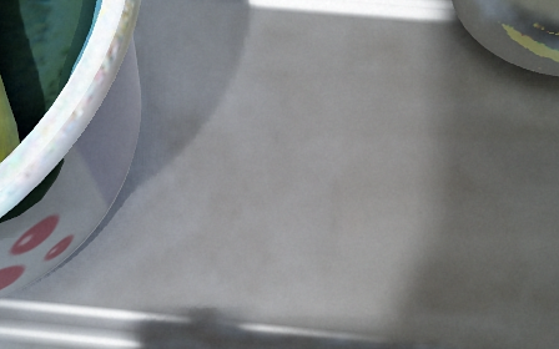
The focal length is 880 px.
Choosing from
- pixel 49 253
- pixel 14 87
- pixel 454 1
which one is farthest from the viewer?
pixel 454 1

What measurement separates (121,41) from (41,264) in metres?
0.055

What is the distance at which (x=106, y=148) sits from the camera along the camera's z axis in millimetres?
147

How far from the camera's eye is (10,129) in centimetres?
12.0

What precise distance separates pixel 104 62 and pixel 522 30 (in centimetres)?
8.6

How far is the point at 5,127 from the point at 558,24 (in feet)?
0.333

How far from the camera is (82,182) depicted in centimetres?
14.4

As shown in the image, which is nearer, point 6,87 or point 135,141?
point 6,87

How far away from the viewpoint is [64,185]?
13.7 centimetres

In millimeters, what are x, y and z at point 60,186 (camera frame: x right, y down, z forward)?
(-33, 2, 136)

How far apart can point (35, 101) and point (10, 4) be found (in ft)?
0.052

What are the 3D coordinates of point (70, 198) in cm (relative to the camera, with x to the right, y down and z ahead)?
(-3.4, 0.4, 14.3)

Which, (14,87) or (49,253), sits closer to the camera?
(14,87)

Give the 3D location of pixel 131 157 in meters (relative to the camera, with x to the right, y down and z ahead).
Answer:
(-0.028, -0.003, 0.168)

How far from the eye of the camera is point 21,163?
11.2cm

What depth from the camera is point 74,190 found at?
0.142 meters

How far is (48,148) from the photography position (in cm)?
11.3

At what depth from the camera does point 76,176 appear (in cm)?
13.9

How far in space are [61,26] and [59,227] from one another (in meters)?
0.035

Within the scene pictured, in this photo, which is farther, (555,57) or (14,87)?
(555,57)

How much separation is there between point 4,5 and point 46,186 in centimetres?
2.8

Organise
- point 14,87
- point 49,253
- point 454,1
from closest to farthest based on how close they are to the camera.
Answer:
1. point 14,87
2. point 49,253
3. point 454,1

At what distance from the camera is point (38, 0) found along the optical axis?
132mm
